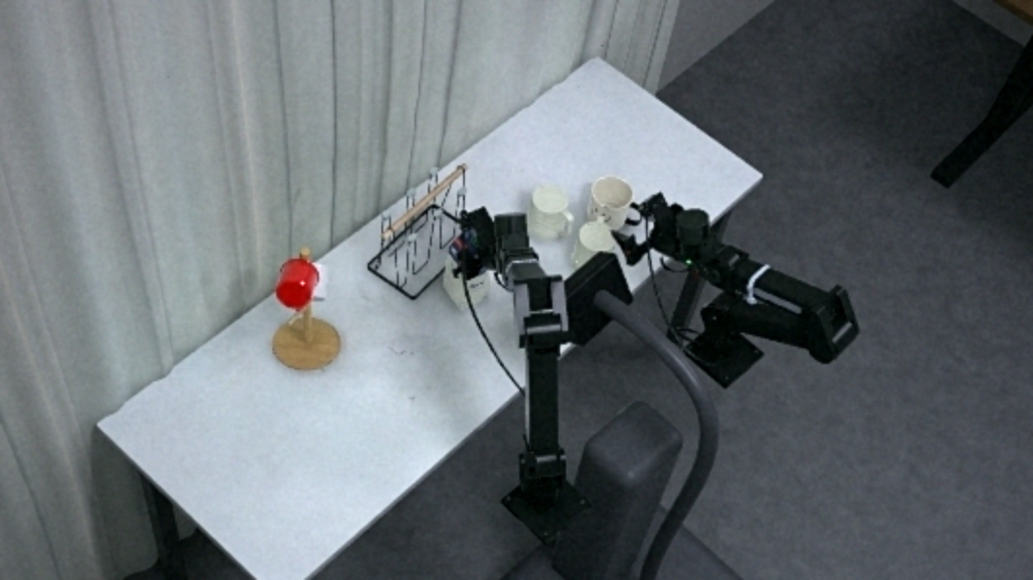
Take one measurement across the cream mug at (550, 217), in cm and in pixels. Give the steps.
Real size ≈ 12.3 cm
Edge pixels: (550, 184), (550, 241)
Size in pixels = 241 - 184 = 57 px
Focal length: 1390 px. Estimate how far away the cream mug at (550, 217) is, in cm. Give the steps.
Depth = focal length × real size / size in pixels = 1390 × 12.3 / 57 = 299.9 cm
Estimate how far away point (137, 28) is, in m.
2.071
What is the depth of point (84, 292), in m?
2.371
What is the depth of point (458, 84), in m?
2.952
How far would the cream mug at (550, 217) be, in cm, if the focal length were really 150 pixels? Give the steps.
Depth = focal length × real size / size in pixels = 150 × 12.3 / 57 = 32.4 cm
